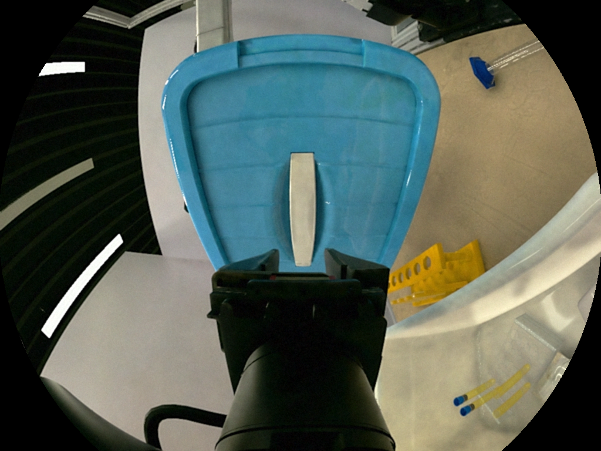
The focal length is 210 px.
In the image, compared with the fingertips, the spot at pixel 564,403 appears lower.
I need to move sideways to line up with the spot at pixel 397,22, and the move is 7 inches to the right.
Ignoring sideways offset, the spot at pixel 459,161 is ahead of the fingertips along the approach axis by 4 inches.
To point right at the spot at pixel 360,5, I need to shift 4 inches to the right and 16 inches up.
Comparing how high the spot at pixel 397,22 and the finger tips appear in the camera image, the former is higher.
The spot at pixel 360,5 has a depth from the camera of 8 inches.
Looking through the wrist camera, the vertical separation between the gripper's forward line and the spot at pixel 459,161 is 6 inches up.
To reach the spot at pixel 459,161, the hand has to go right.
